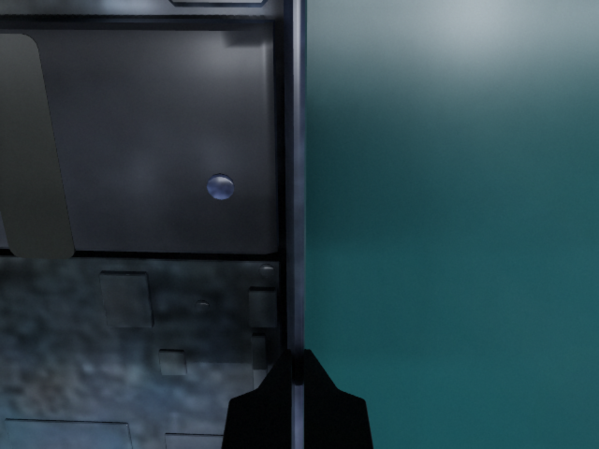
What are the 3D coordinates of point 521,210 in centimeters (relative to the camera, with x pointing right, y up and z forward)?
(7.4, 0.5, 20.2)

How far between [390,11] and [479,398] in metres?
0.153

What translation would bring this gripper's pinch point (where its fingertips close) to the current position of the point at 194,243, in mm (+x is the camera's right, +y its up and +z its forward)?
(-25, 31, -16)

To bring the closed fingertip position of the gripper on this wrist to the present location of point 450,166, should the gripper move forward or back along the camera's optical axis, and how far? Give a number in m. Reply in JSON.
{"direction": "forward", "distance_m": 0.033}

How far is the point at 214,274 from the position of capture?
14.9cm

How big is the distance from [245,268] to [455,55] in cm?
9.0

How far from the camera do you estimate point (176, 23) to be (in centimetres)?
12.3

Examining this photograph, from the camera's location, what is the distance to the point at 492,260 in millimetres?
210

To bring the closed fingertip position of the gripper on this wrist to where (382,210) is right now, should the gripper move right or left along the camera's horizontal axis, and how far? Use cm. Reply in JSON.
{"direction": "right", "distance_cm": 2.8}

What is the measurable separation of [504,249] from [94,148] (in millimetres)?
140

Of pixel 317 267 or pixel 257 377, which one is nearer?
pixel 257 377

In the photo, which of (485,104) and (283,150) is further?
(485,104)

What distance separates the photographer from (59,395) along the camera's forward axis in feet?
0.554

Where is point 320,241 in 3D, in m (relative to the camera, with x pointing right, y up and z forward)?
(0.007, -0.006, 0.207)

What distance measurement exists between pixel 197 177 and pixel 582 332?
0.537 feet

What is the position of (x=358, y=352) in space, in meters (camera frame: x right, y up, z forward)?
(0.023, -0.048, 0.229)

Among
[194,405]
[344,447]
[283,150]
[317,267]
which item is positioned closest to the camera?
[344,447]

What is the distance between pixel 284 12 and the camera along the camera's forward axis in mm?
126

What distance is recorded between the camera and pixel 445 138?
190 millimetres

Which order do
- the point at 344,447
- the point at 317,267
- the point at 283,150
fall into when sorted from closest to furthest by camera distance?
the point at 344,447
the point at 283,150
the point at 317,267

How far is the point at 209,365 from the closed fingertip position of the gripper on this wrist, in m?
0.024

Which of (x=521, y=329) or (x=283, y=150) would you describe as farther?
(x=521, y=329)

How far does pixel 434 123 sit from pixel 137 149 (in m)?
0.096

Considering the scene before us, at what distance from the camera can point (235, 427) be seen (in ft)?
0.376

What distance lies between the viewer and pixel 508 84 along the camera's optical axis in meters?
0.182

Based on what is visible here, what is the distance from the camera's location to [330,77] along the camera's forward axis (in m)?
0.181

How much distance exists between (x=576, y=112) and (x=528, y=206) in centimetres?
3.3
